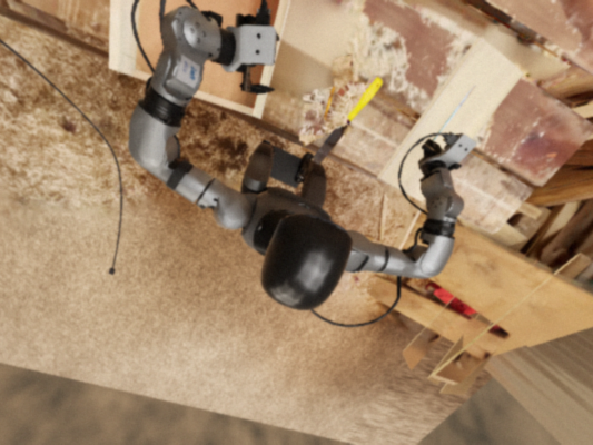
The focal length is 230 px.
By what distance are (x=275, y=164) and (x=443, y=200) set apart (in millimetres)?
1080

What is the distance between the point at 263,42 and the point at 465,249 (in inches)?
62.74

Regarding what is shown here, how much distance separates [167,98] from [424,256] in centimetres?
59.0

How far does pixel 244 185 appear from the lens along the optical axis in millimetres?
834

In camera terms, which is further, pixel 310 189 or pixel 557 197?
pixel 557 197

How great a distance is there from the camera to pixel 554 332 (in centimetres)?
122.4

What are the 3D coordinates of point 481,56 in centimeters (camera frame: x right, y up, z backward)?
(46.0, 41.9, -62.8)

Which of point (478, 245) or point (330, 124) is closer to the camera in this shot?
point (330, 124)

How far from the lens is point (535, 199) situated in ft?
4.172

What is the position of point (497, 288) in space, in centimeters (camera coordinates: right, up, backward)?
(108.6, -36.2, -136.7)

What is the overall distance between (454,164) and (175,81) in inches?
24.65

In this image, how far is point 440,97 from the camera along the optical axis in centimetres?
65.5

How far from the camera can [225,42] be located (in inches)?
13.87

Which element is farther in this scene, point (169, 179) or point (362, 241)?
point (362, 241)

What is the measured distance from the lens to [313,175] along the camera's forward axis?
94.8 cm

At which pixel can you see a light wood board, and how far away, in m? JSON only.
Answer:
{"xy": [478, 65], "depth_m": 0.635}

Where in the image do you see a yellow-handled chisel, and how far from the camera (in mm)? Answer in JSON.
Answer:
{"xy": [375, 81], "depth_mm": 613}

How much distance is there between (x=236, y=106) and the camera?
1.966ft

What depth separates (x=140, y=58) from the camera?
1.818 feet
